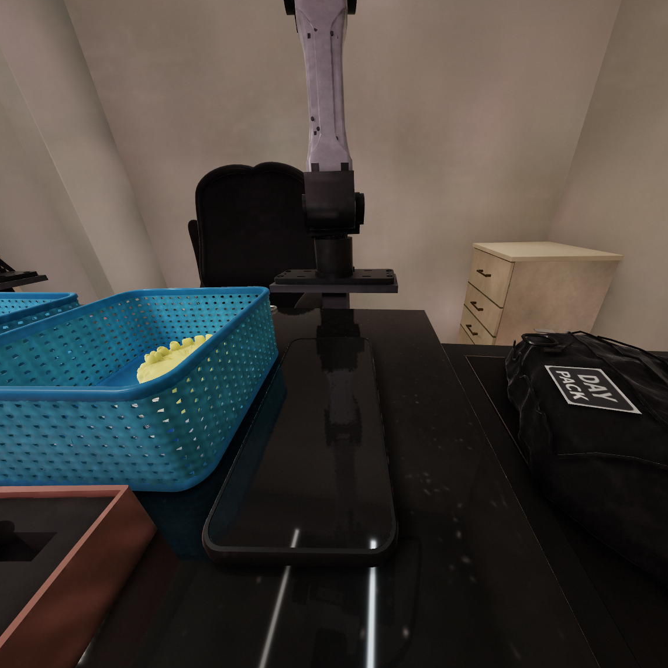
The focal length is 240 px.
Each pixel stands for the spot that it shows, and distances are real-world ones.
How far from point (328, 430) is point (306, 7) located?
1.484 ft

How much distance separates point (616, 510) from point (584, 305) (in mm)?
1239

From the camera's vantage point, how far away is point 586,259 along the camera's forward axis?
867mm

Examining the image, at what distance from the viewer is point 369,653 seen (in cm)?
7.4

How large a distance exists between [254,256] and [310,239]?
242mm

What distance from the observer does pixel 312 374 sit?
180 millimetres

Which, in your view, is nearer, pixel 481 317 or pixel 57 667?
pixel 57 667

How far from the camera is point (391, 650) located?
0.074 metres

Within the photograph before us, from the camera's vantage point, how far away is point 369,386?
0.535 ft

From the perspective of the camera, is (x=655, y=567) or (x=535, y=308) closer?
(x=655, y=567)

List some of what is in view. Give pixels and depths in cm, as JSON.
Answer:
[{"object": "black waist bag", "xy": [640, 459], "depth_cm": 12.5}, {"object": "black phone", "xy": [339, 504], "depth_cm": 10.1}, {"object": "blue basket", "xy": [28, 422], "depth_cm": 10.3}]

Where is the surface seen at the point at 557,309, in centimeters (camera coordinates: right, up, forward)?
(96.1, 11.1, 97.4)

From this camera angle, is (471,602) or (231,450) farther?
(231,450)

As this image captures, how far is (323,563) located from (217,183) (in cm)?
107.3

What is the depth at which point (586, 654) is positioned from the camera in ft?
0.227

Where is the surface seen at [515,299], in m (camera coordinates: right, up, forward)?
(0.790, 0.155, 0.988)

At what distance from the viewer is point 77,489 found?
9.4 centimetres

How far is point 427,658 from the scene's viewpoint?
72 millimetres
